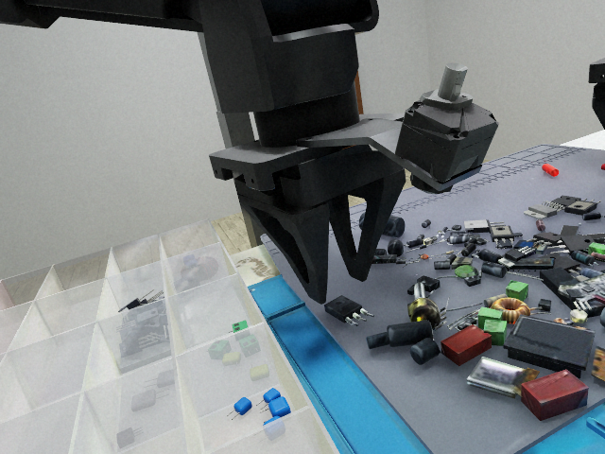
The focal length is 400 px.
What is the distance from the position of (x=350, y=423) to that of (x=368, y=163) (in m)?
0.130

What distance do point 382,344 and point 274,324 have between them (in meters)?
0.084

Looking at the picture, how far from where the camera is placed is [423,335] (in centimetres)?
22.3

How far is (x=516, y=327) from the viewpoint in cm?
21.7

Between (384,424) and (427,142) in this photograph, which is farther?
(384,424)

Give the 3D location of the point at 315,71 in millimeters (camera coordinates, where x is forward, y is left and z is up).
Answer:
(182, -6, 70)

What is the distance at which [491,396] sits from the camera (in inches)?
7.46

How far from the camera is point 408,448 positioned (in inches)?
6.94

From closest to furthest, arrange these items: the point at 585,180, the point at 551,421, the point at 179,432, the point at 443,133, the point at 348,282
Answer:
the point at 443,133, the point at 551,421, the point at 179,432, the point at 348,282, the point at 585,180

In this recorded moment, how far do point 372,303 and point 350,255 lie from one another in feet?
0.128

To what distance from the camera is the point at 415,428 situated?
0.181m

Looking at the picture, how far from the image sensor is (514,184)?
0.430 m

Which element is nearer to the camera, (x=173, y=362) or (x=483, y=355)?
(x=173, y=362)

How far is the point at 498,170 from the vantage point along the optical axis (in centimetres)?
48.5

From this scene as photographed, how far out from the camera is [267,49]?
0.172 metres

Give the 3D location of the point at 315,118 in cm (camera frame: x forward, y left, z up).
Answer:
(19.6, -0.6, 5.3)

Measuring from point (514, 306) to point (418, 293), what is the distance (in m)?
0.055
